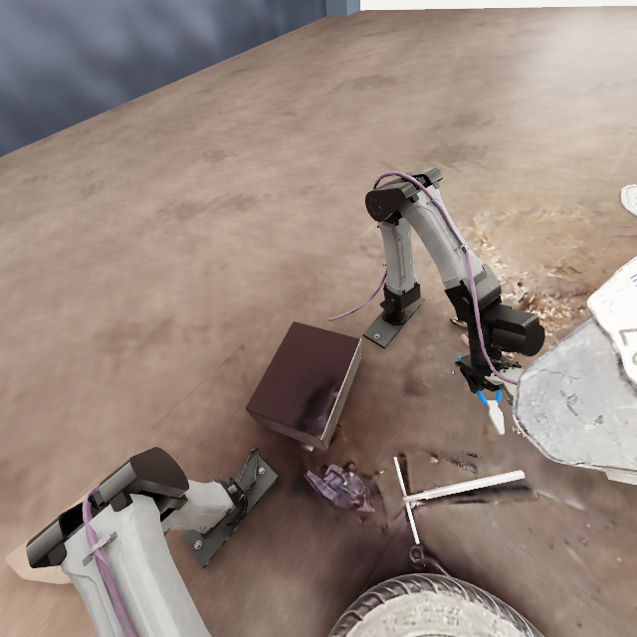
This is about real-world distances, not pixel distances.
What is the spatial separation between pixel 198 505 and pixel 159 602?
207mm

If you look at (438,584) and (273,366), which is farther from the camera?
(273,366)

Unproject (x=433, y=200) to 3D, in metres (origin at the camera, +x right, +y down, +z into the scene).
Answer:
(0.200, -0.206, 0.538)

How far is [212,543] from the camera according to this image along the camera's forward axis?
0.617m

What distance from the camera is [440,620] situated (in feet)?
1.434

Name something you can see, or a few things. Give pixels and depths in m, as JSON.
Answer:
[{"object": "blue handled pliers", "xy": [493, 409], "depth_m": 0.675}, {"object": "t-handle wrench", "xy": [470, 486], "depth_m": 0.619}, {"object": "dark rag", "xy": [334, 479], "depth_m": 0.667}, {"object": "dark rectangular block", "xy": [318, 358], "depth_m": 0.746}]

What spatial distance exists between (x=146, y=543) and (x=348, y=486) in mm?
481

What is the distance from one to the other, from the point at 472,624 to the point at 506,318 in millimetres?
450

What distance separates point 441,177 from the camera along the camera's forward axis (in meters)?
0.552

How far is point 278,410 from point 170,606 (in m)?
0.453

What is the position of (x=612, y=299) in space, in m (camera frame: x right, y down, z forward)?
(0.288, -0.019, 0.302)

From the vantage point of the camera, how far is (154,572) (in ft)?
0.788

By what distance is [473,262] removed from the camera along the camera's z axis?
0.553 metres

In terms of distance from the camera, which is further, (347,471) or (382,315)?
(382,315)

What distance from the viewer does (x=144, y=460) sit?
0.309 meters

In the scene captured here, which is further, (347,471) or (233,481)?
(347,471)

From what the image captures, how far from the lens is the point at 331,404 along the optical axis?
67.3 centimetres

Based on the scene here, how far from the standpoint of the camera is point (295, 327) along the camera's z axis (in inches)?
31.94
